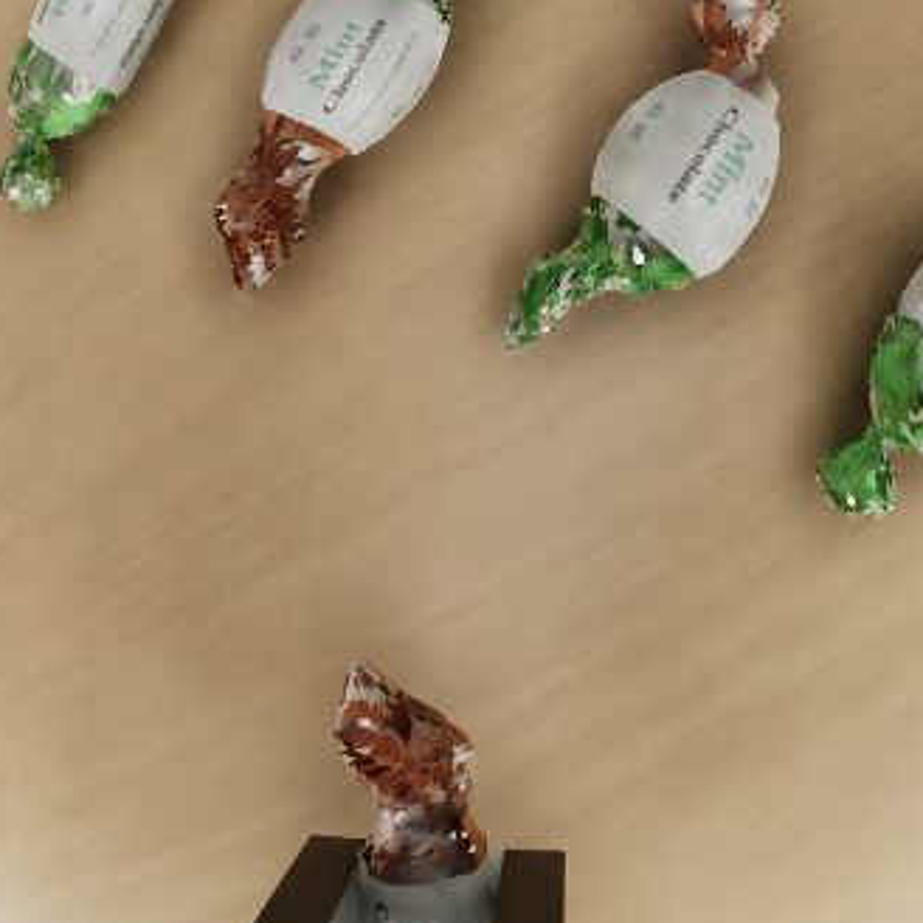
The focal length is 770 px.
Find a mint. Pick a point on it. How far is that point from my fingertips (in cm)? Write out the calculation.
Where the fingertips would meet: at (439, 909), depth ≈ 7.2 cm
Mint: at (648, 167), depth ≈ 8.8 cm
Ahead = object depth - fingertip depth = 8.8 - 7.2 = 1.6 cm
Right of the fingertips ≈ 2.4 cm
Down from the fingertips ≈ -8.5 cm
Straight-line distance = sqrt(ahead^2 + right^2 + down^2) = sqrt(1.6^2 + 2.4^2 + (-8.5)^2) = 9.0 cm
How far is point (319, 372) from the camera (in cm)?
10.0
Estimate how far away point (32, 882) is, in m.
0.098
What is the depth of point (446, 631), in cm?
9.9
